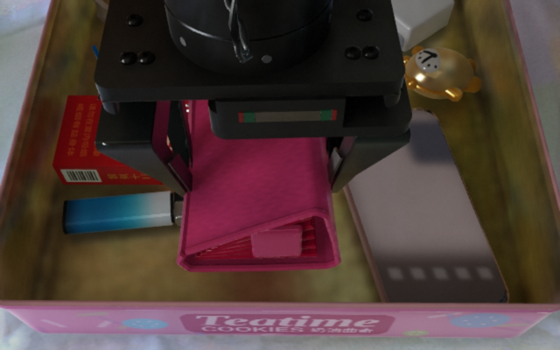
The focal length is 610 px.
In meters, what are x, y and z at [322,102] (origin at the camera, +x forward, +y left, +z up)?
(0.200, -0.014, 0.024)

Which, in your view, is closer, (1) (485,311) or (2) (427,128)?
(1) (485,311)

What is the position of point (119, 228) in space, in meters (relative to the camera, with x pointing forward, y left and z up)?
(0.366, 0.097, -0.033)

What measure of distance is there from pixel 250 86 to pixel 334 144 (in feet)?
0.307

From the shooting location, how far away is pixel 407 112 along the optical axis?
0.705 feet

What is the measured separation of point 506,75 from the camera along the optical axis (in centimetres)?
38.6

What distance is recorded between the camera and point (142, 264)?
361 mm

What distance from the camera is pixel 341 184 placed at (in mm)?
273

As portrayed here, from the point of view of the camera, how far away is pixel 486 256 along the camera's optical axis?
0.355 meters

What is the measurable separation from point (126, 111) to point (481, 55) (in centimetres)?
29.5

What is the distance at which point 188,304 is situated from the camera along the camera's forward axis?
0.937 ft

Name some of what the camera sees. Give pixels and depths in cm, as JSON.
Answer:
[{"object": "blue gradient stick", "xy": [157, 207], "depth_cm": 36.7}]

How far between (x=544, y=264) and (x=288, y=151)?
0.168 m

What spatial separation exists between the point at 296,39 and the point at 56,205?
0.248 meters

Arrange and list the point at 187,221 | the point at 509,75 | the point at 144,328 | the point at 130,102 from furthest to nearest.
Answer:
1. the point at 509,75
2. the point at 144,328
3. the point at 187,221
4. the point at 130,102

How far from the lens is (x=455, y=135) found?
0.415 metres

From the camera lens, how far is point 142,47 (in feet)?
0.673

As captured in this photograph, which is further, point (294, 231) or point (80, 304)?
point (80, 304)
